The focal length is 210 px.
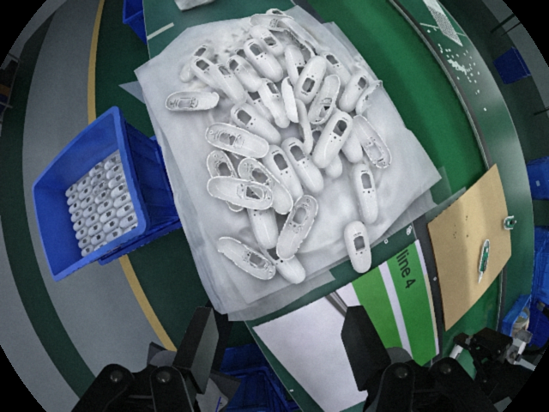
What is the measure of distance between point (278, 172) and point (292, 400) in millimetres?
1247

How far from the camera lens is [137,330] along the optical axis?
3.471 feet

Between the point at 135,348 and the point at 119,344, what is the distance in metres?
0.156

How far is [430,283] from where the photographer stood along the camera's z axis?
33.8 cm

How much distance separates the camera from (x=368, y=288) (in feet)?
1.086

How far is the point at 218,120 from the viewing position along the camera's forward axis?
32.6cm

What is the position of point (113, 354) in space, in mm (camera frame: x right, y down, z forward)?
(-1291, 1194, 1045)

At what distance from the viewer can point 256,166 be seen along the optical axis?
0.302 metres

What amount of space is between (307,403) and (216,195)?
0.498 meters

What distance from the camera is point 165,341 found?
1.064m

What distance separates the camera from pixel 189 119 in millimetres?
324

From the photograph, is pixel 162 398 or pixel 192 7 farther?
pixel 192 7

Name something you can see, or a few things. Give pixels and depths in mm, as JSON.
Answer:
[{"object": "white plastic housing", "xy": [358, 228], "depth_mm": 296}, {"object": "large packing sheet", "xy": [210, 264], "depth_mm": 325}, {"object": "flat tan board", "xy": [458, 263], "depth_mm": 337}]

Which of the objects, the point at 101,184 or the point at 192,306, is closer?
the point at 101,184

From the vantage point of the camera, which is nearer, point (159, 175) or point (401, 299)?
point (401, 299)

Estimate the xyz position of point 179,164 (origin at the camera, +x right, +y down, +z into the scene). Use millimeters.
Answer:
(-157, -69, 323)

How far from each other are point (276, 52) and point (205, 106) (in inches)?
6.13

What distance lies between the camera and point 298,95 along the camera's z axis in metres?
0.304
